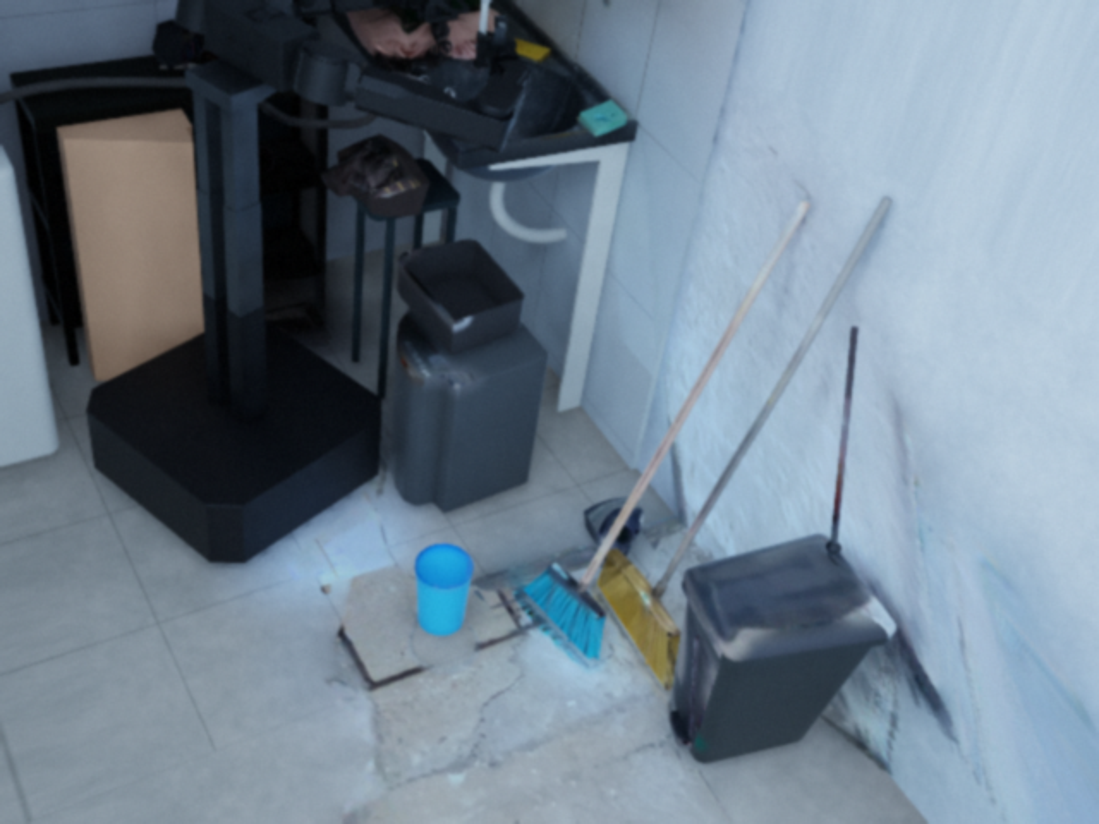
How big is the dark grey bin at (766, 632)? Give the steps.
Real size ≈ 53.3 cm
Edges: (674, 672), (889, 616)
Size in the image = √((889 − 674)² + (672 − 616)²) = 222 px
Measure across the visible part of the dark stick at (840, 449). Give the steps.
Real size ≈ 51.0 cm
Edges: (833, 554), (850, 329)
Size in the image = √((850 − 833)² + (554 − 329)²) = 226 px
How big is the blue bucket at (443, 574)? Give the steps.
Real size ≈ 22.7 cm
Edges: (443, 544), (443, 634)
Size in the image = 634 − 544 = 90 px
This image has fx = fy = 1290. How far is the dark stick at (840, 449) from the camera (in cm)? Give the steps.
Depth = focal length × real size ÷ size in the image = 1290 × 51.0 ÷ 226 = 291.1 cm
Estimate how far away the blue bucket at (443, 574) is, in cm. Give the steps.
Depth = focal length × real size ÷ size in the image = 1290 × 22.7 ÷ 90 = 325.4 cm
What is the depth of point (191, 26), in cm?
293.7
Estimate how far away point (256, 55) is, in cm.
283.5
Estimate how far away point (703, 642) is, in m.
2.876
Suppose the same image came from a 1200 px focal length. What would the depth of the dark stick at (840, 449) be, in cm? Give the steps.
Depth = focal length × real size ÷ size in the image = 1200 × 51.0 ÷ 226 = 270.8 cm
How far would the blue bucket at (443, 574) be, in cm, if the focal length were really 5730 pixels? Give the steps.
Depth = focal length × real size ÷ size in the image = 5730 × 22.7 ÷ 90 = 1445.2 cm
